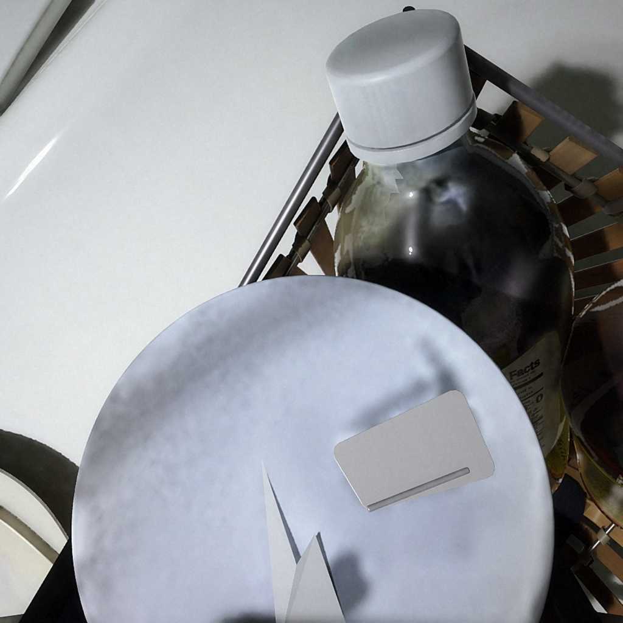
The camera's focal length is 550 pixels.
Input: Self-check: in my camera frame, up or down to aim at pixel column 24, row 8?
Output: up
Input: Please report the distance between the lens and pixel column 535, row 306. Use cm. Digits only.
Output: 13.7
Input: How far do the fingertips need to slide left or right to match up with pixel column 535, row 306? Use cm. Digits only. Use signs: + is left.
Output: -5.5
Input: Hey, is pixel column 165, row 193 within 7cm of your fingertips right now?
Output: No.
Input: I need to line up with pixel column 24, row 8. How far sideways? Use cm. Digits only. Count left as positive.
Output: +12.4
Input: Which direction along the image's vertical axis must the gripper shift to point at pixel column 535, row 306?
Output: up
Input: What forward distance along the gripper's pointing direction separates the fingertips from pixel column 24, row 8? Use cm. Digits only.
Output: 15.5
